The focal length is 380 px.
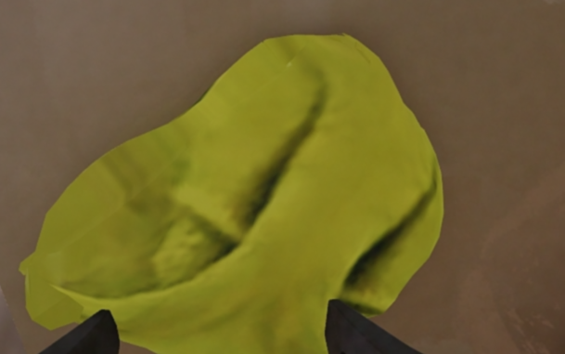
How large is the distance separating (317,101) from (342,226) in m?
0.036

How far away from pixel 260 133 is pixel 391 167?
0.121 feet

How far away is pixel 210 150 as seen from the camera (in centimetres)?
9.8

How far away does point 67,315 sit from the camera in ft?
0.311

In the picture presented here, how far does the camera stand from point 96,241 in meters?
0.087

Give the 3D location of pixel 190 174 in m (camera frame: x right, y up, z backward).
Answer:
(-0.024, 0.000, -0.094)

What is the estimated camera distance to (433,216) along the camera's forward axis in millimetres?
116

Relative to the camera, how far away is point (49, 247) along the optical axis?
0.095 meters

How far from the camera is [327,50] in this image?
106mm

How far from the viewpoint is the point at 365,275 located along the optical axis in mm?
117

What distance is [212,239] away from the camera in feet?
0.323

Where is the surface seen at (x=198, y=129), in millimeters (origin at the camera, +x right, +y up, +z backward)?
(-24, 12, -104)

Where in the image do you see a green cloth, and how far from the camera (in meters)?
(280, 177), 0.106 meters
